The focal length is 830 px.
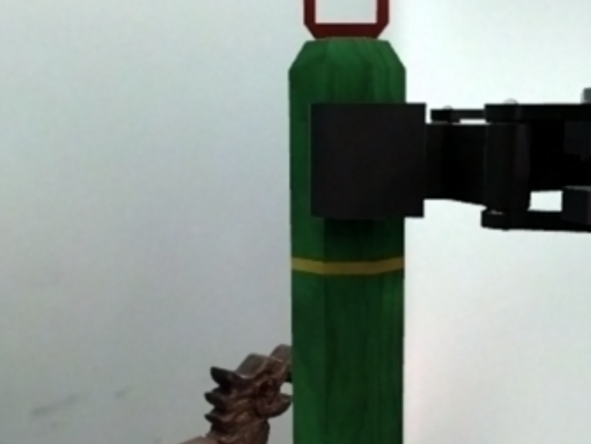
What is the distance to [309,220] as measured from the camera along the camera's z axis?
141 millimetres

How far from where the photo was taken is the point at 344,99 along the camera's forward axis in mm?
136

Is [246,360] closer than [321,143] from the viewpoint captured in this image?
No

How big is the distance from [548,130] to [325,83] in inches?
1.82

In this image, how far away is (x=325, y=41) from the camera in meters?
0.138

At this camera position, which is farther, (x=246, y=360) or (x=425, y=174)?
(x=246, y=360)

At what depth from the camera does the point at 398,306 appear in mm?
144

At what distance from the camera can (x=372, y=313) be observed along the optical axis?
0.140 m

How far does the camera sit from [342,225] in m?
0.138

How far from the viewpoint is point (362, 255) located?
0.139 meters

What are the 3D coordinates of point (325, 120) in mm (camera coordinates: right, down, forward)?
(5, -16, 128)

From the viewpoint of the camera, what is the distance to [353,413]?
5.60 inches

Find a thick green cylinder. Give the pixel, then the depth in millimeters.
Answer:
(344, 355), 141 millimeters

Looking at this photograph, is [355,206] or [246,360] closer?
[355,206]

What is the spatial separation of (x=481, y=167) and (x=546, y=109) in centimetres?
1.3

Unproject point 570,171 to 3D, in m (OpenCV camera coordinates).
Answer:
(0.051, -0.009, 0.153)
